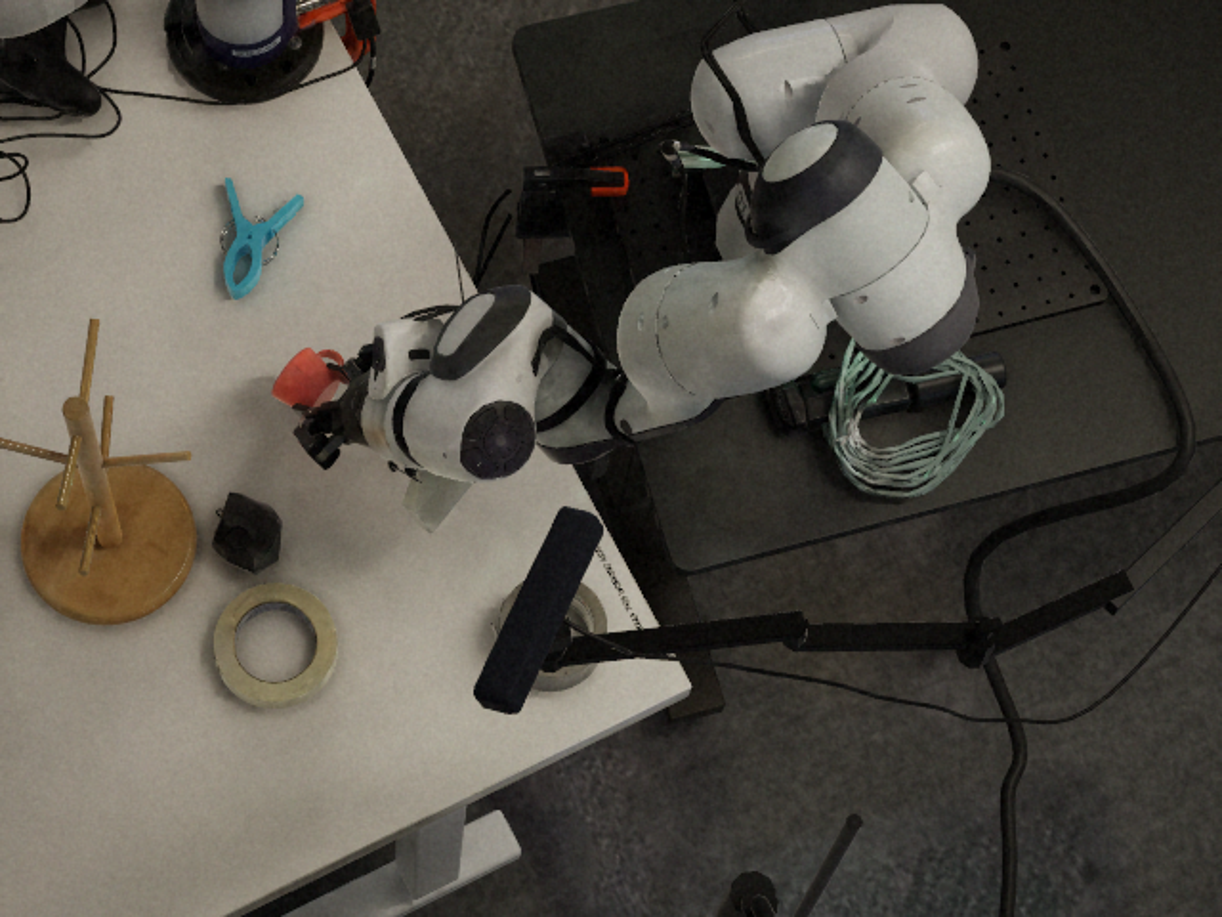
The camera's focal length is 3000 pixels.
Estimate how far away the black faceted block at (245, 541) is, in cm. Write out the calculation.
Real size ≈ 6.9 cm
Edges: (242, 570), (252, 498)
Size in the image = √((252 − 242)² + (570 − 498)²) = 73 px
Distance from the camera = focal length × real size ÷ size in the image = 3000 × 6.9 ÷ 73 = 283.6 cm
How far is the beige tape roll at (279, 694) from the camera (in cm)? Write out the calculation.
Real size ≈ 12.0 cm
Edges: (275, 583), (275, 708)
Size in the image = 708 − 583 = 125 px
Distance from the camera = focal length × real size ÷ size in the image = 3000 × 12.0 ÷ 125 = 288.0 cm
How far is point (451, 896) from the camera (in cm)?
350.5
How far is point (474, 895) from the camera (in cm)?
350.8
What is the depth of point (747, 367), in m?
2.336
